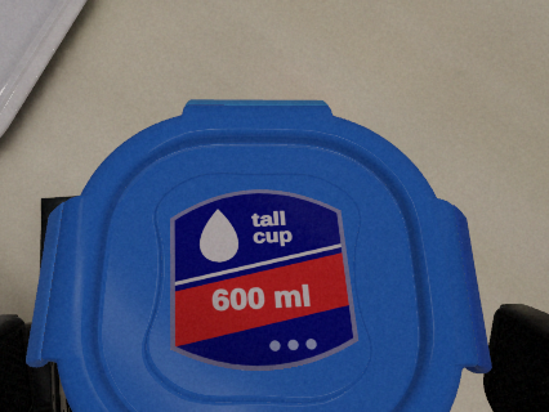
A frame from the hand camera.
The depth of pixel (x=406, y=23) is 34.6cm.
To center pixel (x=406, y=23) on the tool axis, the gripper moves 10.1cm right and 6.1cm up.
The move that takes the tool tip to pixel (x=541, y=81), in its own frame, is 17.4cm right, 2.9cm up and 23.1cm forward.
